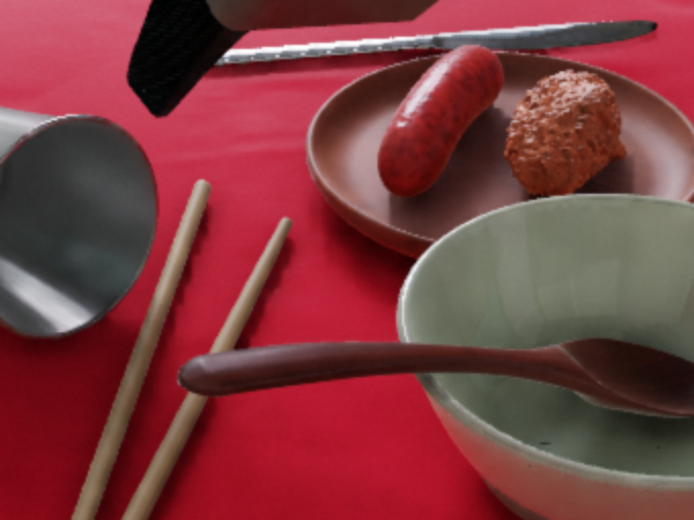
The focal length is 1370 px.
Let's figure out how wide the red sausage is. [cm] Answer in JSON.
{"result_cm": 2.5}
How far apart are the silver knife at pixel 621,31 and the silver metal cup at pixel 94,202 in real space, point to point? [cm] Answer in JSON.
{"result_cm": 27.5}
